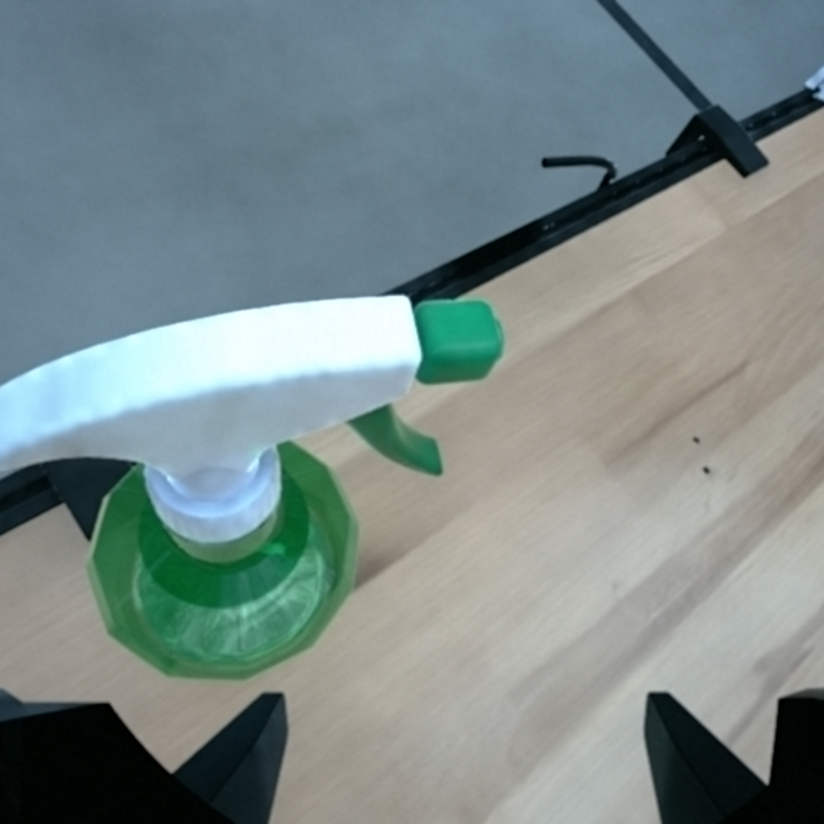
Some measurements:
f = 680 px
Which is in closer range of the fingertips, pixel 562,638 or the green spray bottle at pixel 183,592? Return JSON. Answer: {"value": "green spray bottle"}
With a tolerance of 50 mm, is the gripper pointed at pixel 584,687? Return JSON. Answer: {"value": false}
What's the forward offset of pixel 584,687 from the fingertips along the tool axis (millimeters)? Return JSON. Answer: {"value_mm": 128}
